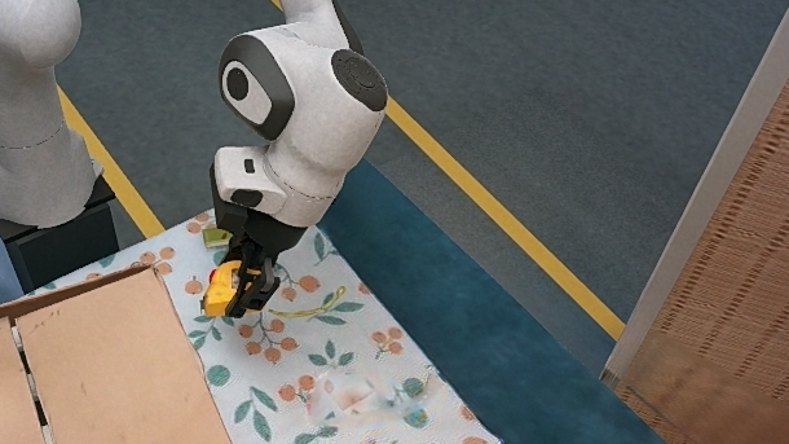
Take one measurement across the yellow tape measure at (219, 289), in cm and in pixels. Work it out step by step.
True span ≈ 7.3 cm
Endpoints: (210, 315), (231, 261)
Span in pixels = √((231 - 210)² + (315 - 261)²) = 58 px
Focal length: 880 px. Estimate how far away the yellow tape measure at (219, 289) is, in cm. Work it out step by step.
Distance from the camera = focal length · true span / span in pixels = 880 · 7.3 / 58 = 110.8 cm
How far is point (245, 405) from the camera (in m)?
1.11
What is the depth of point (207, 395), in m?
0.91
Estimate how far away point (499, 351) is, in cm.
118.0
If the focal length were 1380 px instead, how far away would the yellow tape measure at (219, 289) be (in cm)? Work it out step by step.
Distance from the camera = focal length · true span / span in pixels = 1380 · 7.3 / 58 = 173.7 cm
